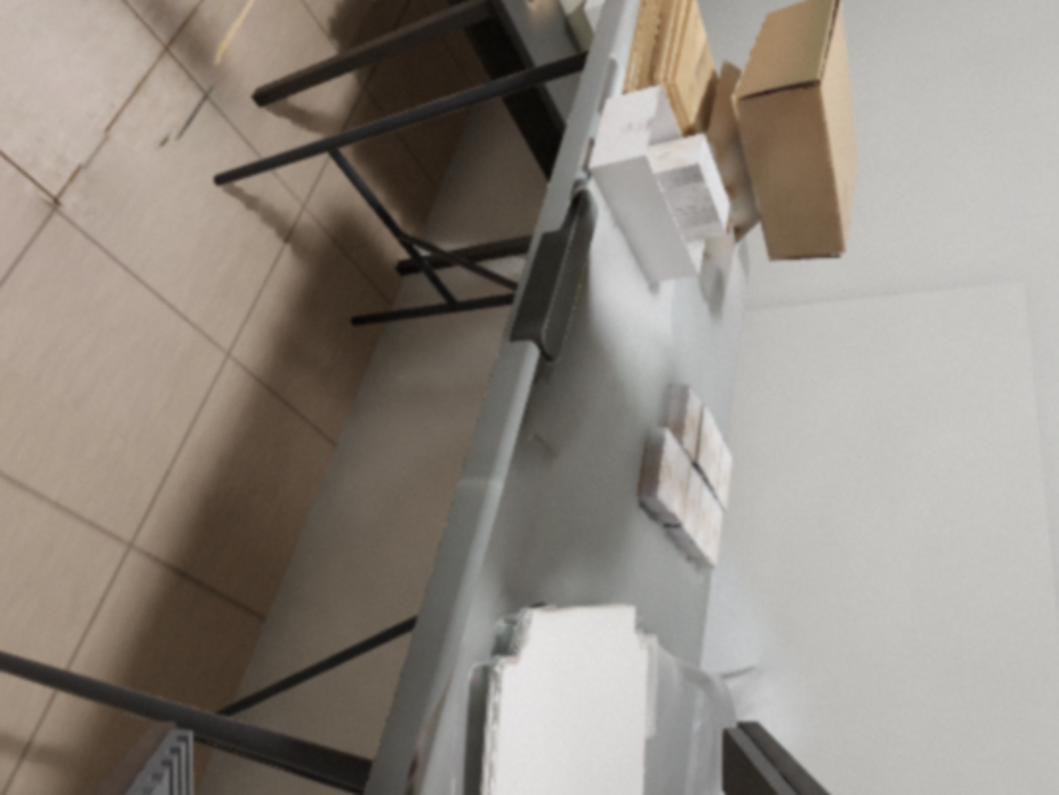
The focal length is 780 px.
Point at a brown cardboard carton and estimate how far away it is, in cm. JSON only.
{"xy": [804, 67], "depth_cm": 89.9}
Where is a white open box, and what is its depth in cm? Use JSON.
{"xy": [617, 150], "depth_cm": 85.3}
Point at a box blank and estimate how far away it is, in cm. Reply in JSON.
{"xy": [560, 772], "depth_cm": 67.3}
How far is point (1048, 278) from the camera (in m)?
1.181
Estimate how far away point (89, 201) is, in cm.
135.6
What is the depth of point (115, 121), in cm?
140.6
